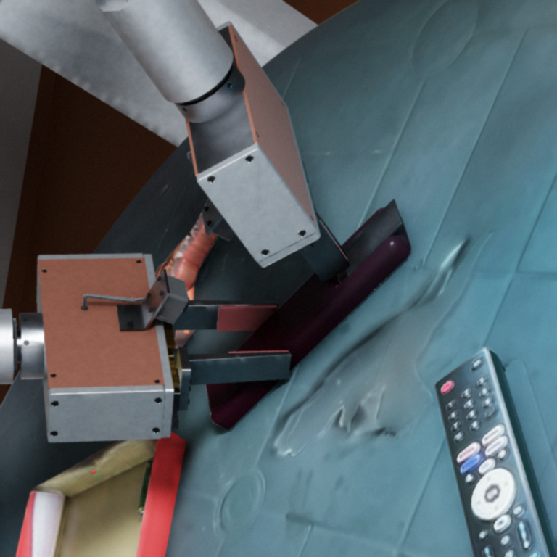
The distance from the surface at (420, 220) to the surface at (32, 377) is 1 foot.
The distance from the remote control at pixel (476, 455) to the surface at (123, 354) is 1 foot.
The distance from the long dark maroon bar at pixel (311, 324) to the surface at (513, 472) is 1 foot.
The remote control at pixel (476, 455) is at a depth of 3 feet.
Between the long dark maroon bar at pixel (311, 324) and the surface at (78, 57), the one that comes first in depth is the long dark maroon bar at pixel (311, 324).
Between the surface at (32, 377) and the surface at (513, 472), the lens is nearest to the surface at (513, 472).
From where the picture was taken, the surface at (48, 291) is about 4 feet away.
